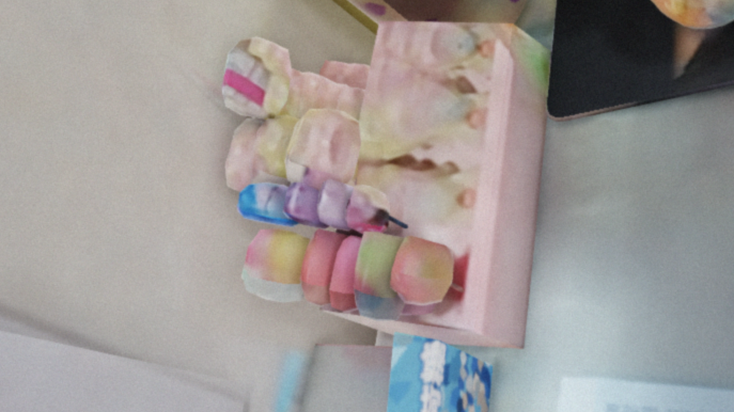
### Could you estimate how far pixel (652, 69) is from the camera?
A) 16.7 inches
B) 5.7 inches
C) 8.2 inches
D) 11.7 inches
A

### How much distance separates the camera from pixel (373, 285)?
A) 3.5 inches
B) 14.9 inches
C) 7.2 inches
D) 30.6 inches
B

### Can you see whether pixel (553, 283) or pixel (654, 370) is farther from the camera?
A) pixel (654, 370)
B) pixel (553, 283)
B

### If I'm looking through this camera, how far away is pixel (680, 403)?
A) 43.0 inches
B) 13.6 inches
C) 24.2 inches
B

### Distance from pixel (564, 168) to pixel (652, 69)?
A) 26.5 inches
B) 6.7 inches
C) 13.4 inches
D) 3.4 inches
D

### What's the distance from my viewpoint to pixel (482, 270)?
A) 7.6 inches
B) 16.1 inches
B

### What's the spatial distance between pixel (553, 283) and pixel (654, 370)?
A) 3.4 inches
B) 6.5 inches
A

